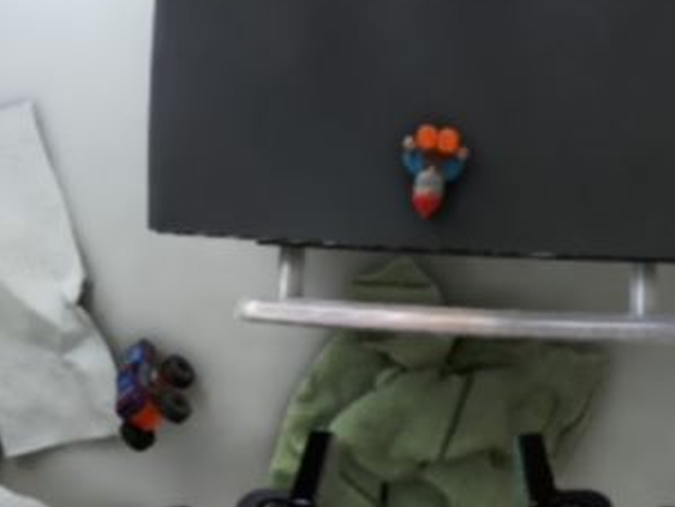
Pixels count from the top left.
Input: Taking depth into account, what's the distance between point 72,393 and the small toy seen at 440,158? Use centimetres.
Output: 41.6 cm.
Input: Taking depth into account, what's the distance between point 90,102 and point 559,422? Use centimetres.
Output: 41.0 cm.
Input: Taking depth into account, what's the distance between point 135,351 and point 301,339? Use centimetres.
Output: 12.9 cm.
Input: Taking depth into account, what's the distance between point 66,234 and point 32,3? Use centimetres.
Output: 18.1 cm.
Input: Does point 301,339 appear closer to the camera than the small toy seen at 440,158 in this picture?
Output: No.
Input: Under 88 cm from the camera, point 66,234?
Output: Yes.
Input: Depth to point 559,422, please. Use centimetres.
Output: 46.6 cm.
